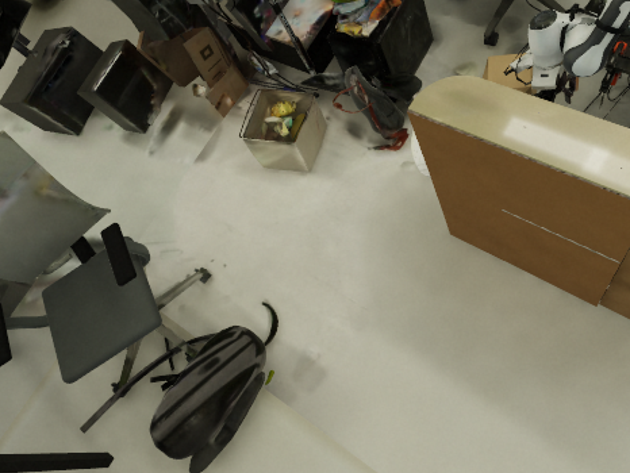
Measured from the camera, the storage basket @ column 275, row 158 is 2.6 m away.
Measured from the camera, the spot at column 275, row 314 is 2.5 m away.
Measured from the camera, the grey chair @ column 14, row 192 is 2.0 m away.
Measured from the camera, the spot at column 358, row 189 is 2.5 m away.
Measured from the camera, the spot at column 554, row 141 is 1.3 m away.
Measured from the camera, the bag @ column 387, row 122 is 2.4 m away.
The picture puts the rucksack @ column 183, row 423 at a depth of 2.2 m.
